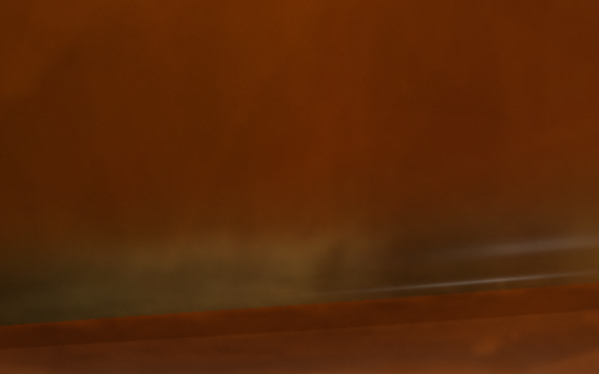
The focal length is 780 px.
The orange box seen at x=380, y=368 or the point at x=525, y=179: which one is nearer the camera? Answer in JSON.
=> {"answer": "point at x=525, y=179"}
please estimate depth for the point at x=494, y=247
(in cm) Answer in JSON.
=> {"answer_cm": 15.4}
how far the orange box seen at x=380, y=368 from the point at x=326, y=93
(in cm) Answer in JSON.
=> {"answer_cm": 7.5}
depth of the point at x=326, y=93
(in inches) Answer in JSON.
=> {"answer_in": 7.1}
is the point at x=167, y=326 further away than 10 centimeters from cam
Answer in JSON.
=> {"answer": true}
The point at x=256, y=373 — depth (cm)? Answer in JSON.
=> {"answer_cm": 21.6}
